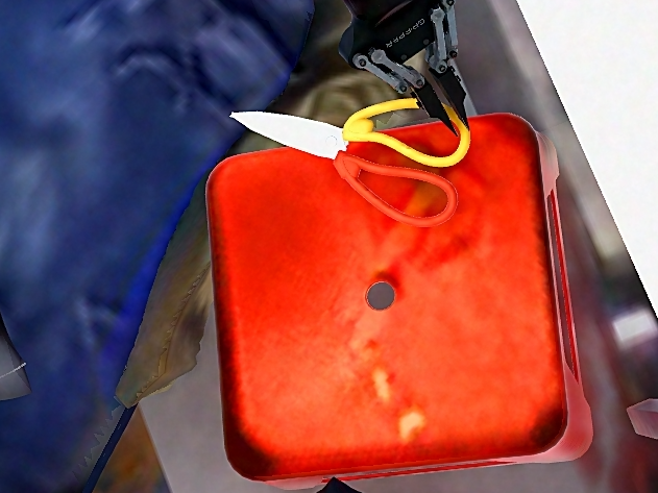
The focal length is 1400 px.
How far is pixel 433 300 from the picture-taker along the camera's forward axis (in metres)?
1.115

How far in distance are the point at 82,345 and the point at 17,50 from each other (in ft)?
1.056

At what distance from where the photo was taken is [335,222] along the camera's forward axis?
1130mm

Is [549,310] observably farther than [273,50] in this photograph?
No

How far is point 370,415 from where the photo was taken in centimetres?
111.2

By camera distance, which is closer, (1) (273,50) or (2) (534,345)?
(2) (534,345)

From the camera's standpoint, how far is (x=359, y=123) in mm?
1092

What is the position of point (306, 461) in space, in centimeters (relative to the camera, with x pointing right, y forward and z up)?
(-1.8, 111.4, -16.9)

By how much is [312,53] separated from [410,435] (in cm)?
54.9

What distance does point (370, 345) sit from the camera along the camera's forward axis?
1.117 metres

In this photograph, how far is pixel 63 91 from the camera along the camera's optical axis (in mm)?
1491

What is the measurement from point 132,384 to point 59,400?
8.1 cm

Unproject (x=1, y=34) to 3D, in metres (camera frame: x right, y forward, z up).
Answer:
(-0.350, 1.498, 0.226)

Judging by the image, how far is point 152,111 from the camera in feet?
4.890

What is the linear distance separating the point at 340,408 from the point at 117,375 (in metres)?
0.452

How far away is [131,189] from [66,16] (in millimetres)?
198

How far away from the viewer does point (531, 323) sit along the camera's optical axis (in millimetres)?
1105

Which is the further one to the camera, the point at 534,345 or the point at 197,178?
the point at 197,178

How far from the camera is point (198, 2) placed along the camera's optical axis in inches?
57.99

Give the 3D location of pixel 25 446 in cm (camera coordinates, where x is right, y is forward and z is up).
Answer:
(-31.7, 148.0, -20.9)

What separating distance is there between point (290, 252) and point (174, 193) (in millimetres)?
390
